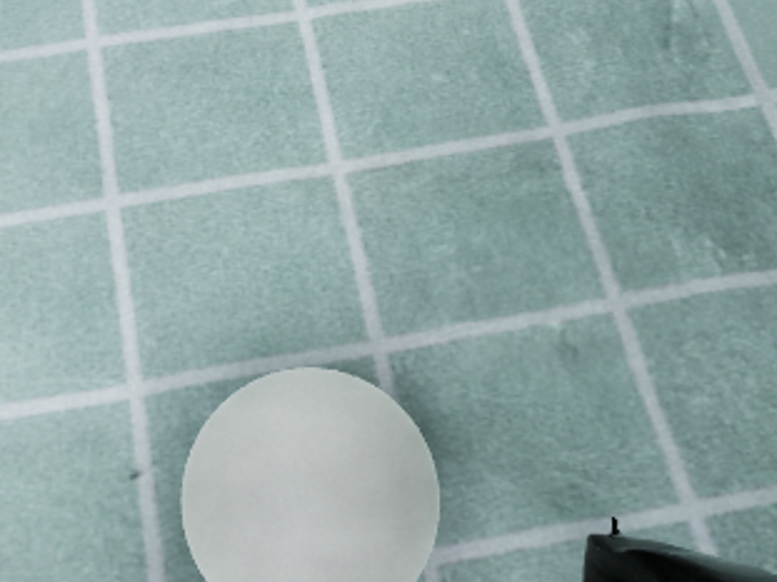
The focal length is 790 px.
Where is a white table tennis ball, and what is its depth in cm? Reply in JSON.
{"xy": [353, 485], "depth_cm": 10.6}
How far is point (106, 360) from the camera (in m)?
0.154
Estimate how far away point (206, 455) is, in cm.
11.5
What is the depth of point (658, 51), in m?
0.176
